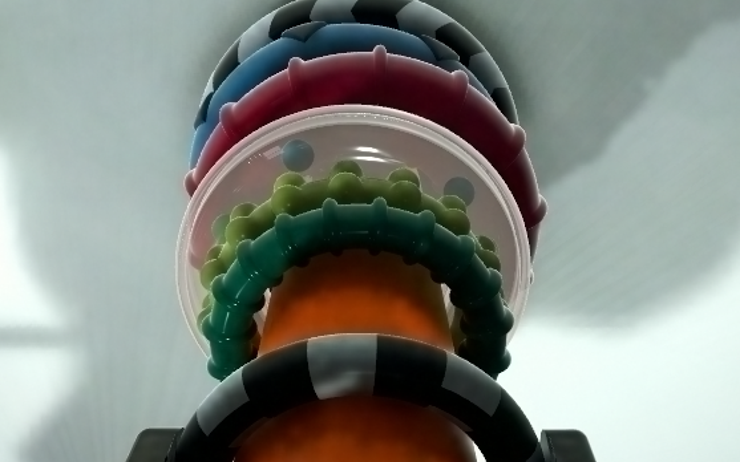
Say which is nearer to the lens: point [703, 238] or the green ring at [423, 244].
green ring at [423, 244]

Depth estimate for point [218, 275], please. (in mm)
163

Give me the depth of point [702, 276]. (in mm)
293

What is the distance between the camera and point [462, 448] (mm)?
118

